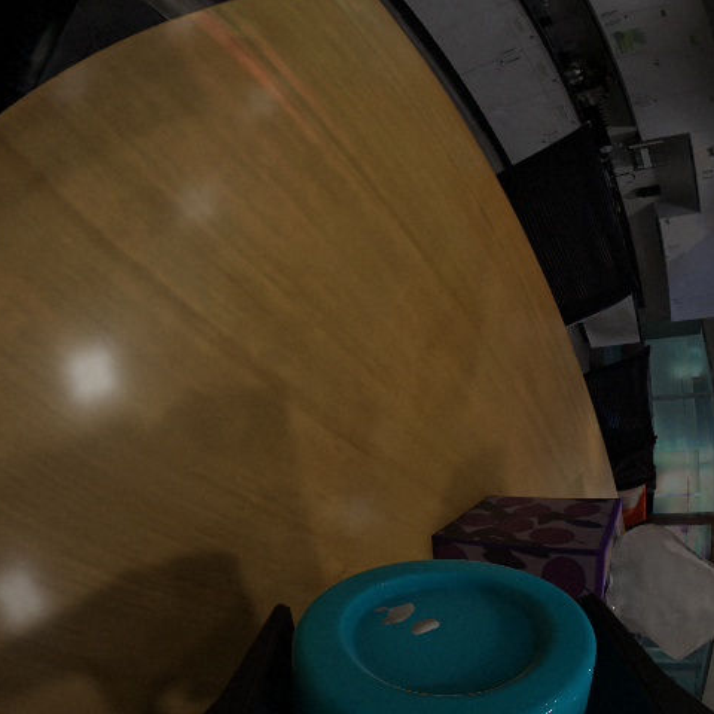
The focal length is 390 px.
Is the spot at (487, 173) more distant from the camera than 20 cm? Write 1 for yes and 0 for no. 1
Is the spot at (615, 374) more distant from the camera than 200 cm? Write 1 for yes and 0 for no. 0
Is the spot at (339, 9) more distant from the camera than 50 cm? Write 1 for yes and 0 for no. 0
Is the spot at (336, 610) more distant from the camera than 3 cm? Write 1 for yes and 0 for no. 1
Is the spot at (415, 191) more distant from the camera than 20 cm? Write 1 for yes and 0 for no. 1
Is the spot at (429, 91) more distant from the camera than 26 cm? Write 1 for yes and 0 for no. 1
